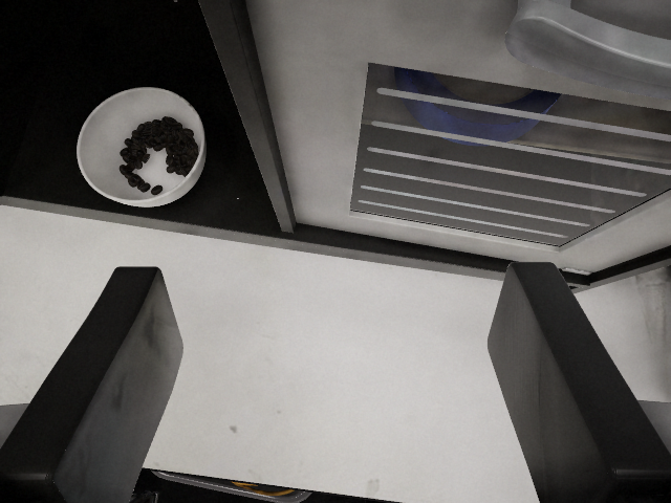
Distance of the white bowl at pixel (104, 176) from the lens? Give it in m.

0.438 meters

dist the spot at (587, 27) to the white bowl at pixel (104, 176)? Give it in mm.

427 millimeters

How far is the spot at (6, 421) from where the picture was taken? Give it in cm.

5.5 centimeters

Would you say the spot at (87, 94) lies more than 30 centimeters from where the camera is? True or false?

True

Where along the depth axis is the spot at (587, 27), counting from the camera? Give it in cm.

13.0 centimeters

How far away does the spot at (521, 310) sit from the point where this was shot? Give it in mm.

71 millimeters

